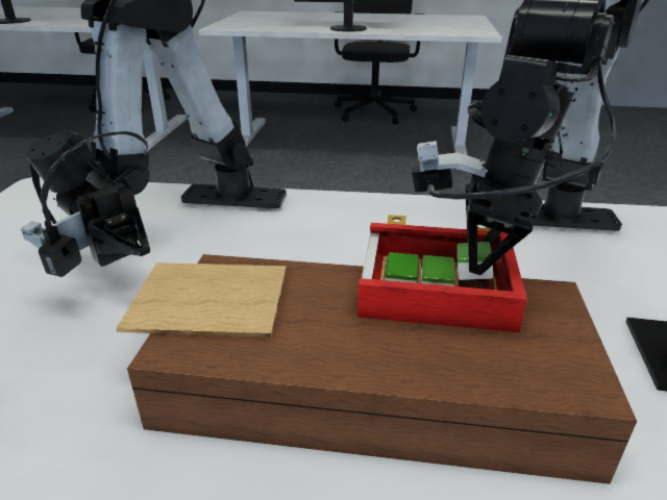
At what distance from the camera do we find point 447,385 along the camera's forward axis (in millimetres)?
506

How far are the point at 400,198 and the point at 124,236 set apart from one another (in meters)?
0.554

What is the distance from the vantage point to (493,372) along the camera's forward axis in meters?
0.522

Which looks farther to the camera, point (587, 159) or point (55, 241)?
point (587, 159)

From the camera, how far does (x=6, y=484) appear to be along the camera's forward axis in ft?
1.695

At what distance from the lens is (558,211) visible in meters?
0.945

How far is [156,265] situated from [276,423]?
0.269 metres

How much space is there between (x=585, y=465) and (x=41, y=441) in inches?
21.75

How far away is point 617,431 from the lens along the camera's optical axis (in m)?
0.479

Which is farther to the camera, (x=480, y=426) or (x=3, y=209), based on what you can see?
(x=3, y=209)

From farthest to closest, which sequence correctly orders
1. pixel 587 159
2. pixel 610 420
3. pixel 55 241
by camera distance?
1. pixel 587 159
2. pixel 55 241
3. pixel 610 420

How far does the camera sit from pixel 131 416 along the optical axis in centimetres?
59.0

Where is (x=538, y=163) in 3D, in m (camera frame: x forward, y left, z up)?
(0.538, -0.208, 0.088)

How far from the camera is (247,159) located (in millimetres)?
993

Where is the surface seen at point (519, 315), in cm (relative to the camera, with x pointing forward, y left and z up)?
(56.1, -19.7, -6.9)

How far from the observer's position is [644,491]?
1.677ft

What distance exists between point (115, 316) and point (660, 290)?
79.9 cm
